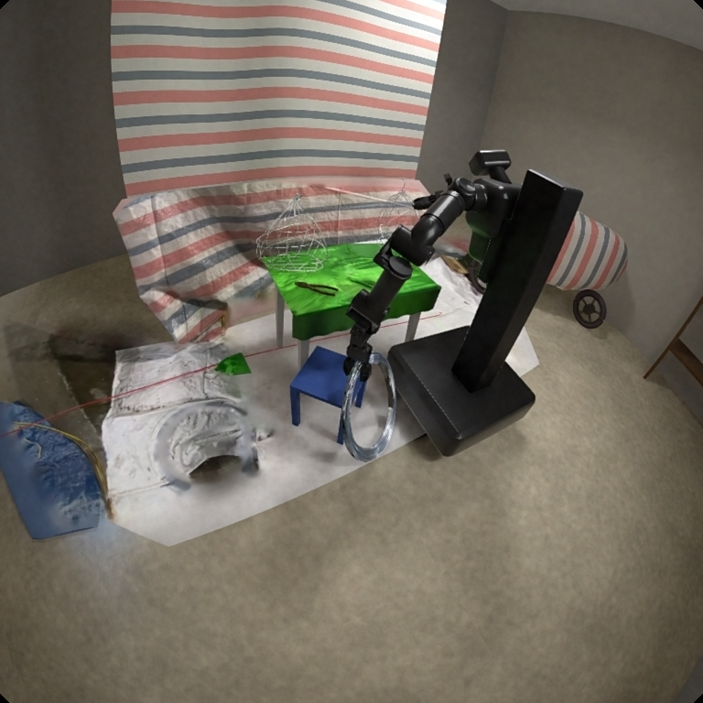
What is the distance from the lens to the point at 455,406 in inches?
55.22

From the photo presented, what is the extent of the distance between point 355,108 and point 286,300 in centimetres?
114.4

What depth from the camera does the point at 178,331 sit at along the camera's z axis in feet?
5.614

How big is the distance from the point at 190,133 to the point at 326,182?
790 millimetres

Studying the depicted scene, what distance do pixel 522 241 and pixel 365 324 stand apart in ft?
2.004

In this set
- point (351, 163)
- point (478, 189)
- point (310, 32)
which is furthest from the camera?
point (351, 163)

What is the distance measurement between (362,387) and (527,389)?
0.822 meters

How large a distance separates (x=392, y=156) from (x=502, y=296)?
1.210 meters

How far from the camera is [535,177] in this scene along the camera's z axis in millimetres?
860

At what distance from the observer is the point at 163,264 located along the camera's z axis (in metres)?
1.463

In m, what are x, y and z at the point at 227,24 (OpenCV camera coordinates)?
(-0.545, -1.439, 0.913)

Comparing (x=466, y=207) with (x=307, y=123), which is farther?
(x=307, y=123)

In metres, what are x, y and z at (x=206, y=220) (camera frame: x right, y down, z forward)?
(-0.759, -0.687, 1.567)

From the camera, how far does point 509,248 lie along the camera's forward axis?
3.475ft

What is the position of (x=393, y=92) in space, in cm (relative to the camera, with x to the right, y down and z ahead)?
(23.3, -144.8, 149.7)

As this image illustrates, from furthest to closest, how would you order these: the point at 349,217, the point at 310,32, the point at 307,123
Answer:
1. the point at 349,217
2. the point at 307,123
3. the point at 310,32

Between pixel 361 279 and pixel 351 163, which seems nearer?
pixel 361 279

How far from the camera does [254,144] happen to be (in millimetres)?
1404

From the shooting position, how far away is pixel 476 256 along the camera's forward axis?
3.959ft

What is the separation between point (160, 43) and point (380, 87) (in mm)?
1150

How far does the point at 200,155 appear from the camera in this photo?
1.313m

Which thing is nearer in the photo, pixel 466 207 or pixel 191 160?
pixel 466 207

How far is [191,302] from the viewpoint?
167.5cm
